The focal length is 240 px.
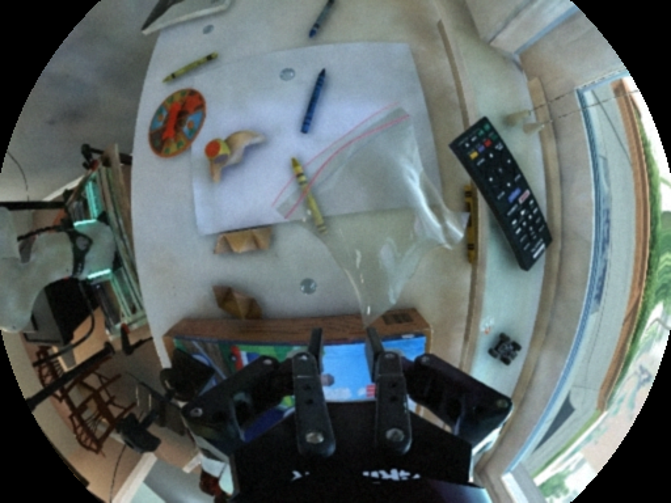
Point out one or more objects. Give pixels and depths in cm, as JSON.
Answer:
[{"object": "clear plastic bag", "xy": [342, 195], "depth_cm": 18.9}, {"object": "round spinner", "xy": [188, 111], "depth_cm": 21.9}, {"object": "blind pull cord", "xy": [514, 121], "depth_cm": 14.5}, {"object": "box", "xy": [202, 326], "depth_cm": 23.5}, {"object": "black remote", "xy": [515, 215], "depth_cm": 15.1}]

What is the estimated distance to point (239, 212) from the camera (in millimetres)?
240

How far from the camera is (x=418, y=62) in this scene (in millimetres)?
217

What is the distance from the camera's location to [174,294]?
256mm

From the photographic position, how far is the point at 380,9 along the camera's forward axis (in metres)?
0.20

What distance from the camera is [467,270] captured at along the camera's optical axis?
0.25m

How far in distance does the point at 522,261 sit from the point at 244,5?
1.568 feet

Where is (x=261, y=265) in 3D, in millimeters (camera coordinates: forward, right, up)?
(251, -81, -15)

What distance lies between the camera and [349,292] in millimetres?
256

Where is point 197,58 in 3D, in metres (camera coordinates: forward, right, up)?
(0.210, -0.191, 0.267)

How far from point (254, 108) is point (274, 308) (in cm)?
23.0

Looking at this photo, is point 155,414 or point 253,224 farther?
point 253,224

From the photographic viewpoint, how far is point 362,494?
0.089 feet

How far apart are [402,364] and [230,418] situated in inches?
3.49

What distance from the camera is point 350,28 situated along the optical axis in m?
0.21

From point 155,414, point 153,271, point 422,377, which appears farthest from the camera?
point 153,271

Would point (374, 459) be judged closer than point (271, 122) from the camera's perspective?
Yes

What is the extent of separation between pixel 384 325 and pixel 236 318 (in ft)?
0.56
